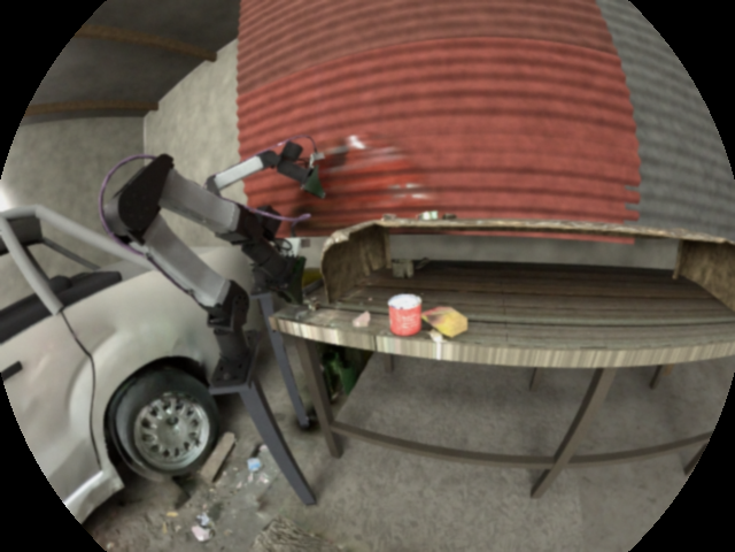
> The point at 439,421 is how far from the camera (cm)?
99.2
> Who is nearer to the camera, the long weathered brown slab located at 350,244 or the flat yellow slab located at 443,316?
flat yellow slab
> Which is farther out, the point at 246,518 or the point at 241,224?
point at 246,518
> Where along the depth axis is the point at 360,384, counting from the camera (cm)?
128.4
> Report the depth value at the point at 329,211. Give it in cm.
108.8
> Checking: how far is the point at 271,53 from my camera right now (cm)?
91.3
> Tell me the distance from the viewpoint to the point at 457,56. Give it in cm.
68.8
